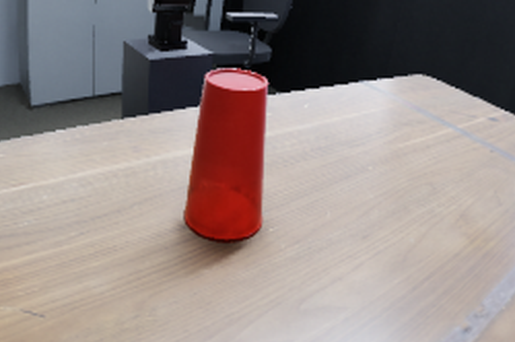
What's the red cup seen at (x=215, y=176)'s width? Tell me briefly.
Close to 0.057 metres.
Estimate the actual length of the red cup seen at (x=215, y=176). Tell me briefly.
Around 0.150 metres long.
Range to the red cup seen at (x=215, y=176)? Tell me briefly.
Roughly 0.362 metres from the viewpoint.
